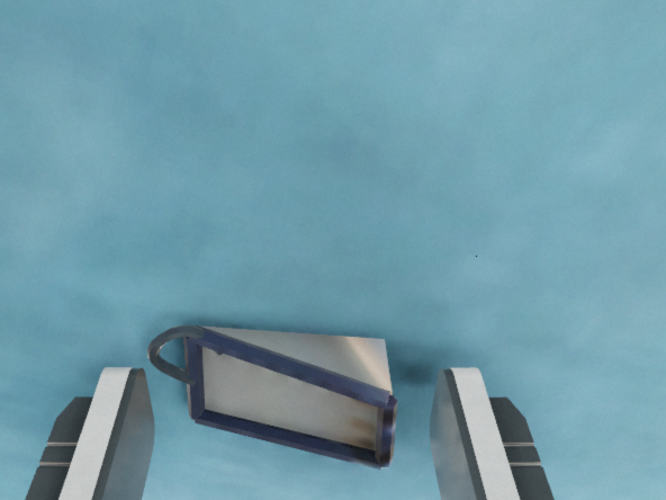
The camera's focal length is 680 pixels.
The range from the camera to the spot at pixel 512,456 is 0.115m.
Between the spot at pixel 547,130 and the small dark-framed wedge located at 257,400, the distance is 0.076m.
Looking through the camera, the spot at pixel 26,447 is about 0.152m away.
Looking at the spot at pixel 547,130 and the small dark-framed wedge located at 257,400, what sits nearer the lens is the spot at pixel 547,130.
The camera sees the spot at pixel 253,435 at a depth of 0.140m.
Looking through the camera, the spot at pixel 579,14 is about 0.100m away.
